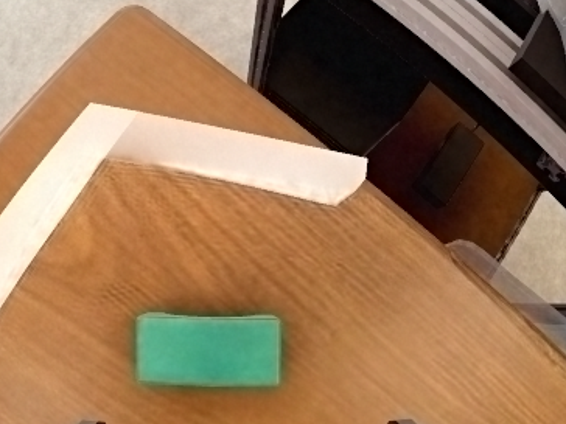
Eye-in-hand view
Prompt: How long is the green arch block physically? Answer in centimetres.
Response: 5.9

Prompt: Along the viewing direction, how far away is the green arch block? Answer in centimetres.
Response: 18.9

